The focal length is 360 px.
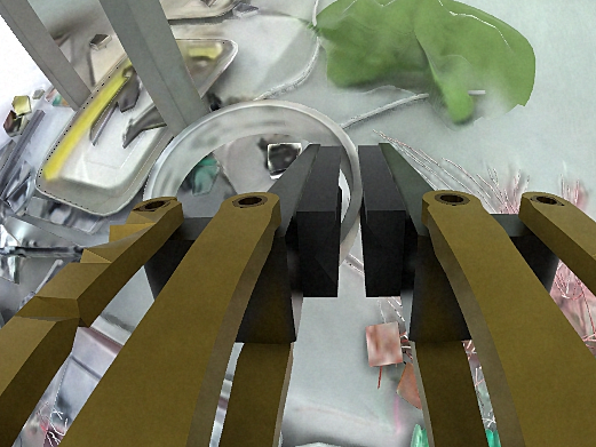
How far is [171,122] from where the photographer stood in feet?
0.989

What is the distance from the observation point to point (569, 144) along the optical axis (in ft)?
0.910

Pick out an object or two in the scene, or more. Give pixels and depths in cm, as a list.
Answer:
- green bag [392,26]: 33.6 cm
- small wired plate [389,343]: 22.5 cm

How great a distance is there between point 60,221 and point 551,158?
0.502m

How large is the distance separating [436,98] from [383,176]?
0.884ft

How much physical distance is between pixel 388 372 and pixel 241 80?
1.093 feet

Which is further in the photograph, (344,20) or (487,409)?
(344,20)

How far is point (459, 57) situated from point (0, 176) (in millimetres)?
612

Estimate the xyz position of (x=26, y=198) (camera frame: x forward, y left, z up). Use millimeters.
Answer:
(362, 340, 34)

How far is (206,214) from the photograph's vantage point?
30.4 centimetres

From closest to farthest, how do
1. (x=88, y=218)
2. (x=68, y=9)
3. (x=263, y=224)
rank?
1. (x=263, y=224)
2. (x=88, y=218)
3. (x=68, y=9)

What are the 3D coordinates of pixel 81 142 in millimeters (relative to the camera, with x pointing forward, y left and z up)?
(391, 275, 103)

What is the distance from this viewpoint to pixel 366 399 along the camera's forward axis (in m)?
0.218

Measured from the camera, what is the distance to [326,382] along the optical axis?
22.9 cm

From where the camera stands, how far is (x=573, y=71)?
32.2 cm

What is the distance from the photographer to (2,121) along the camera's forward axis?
0.499 meters

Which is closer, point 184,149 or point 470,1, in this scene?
point 184,149

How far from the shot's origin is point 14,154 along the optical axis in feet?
1.364
